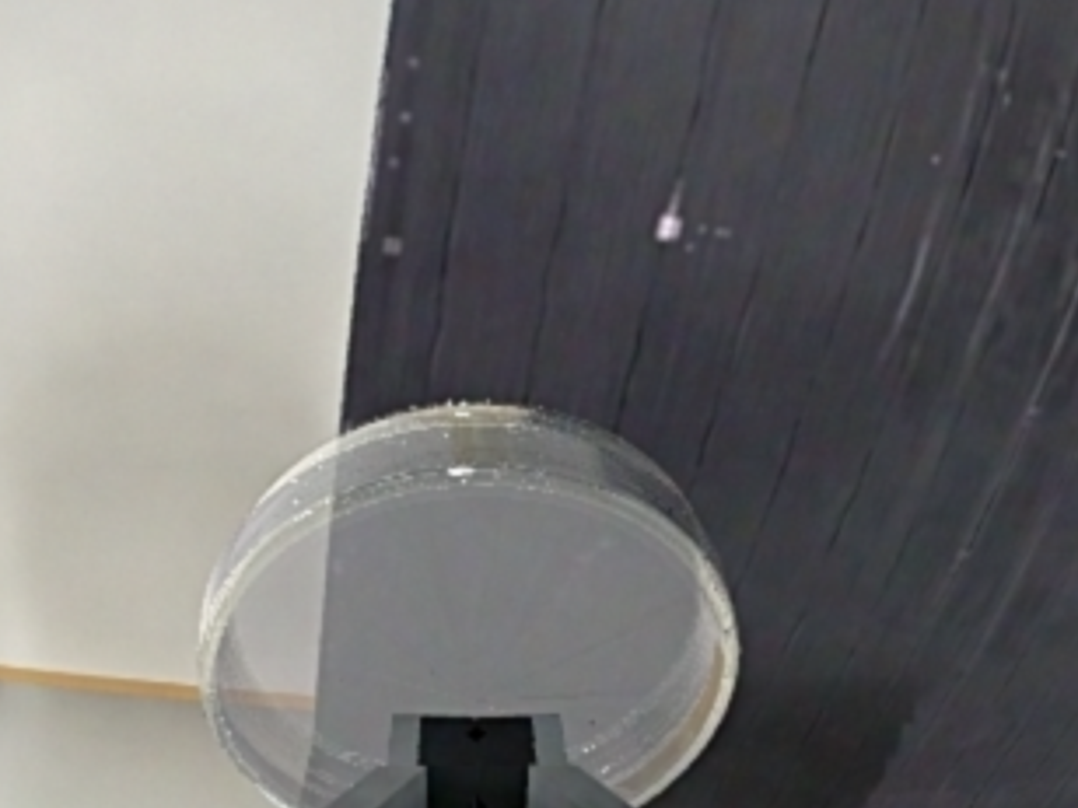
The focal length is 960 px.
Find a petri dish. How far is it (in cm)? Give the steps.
Position in the image: (299, 634)
Opposite edges: (200, 629), (730, 607)
Size in pixels = sqrt((730 - 200)^2 + (629 - 607)^2) = 530 px
Actual size: about 8.6 cm
Distance from the camera = focal length * actual size / size in pixels = 960 * 8.6 / 530 = 15.6 cm
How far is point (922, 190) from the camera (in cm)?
13.3
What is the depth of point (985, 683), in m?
0.199
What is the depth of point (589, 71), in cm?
12.3
